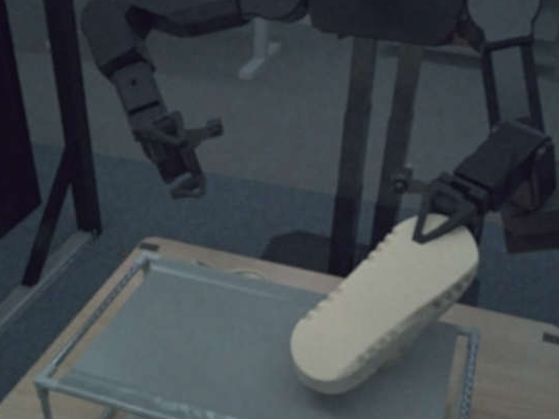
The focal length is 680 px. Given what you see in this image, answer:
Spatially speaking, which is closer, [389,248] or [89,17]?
[389,248]

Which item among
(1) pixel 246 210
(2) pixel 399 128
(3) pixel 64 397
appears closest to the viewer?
(3) pixel 64 397

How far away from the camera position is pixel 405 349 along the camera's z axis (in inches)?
30.29

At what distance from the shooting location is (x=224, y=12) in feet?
4.23

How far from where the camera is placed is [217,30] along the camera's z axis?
1.33 meters

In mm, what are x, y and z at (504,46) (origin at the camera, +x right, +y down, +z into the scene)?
(371, -269, 1143)

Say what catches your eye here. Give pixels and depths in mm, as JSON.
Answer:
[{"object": "beige clog", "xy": [361, 325], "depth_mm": 734}]

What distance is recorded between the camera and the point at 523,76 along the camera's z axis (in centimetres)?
112.9

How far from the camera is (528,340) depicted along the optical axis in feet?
3.78

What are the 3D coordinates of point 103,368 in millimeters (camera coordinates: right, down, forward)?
(-208, 187, 794)

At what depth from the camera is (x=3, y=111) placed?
2.23 m

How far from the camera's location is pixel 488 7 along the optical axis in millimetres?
1145

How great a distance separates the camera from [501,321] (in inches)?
46.87

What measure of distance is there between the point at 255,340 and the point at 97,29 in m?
0.78

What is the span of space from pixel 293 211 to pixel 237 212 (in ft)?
0.71

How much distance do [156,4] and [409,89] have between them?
1.740 feet

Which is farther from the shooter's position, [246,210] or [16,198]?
[246,210]

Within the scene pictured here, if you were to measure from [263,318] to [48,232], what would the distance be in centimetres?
143.4
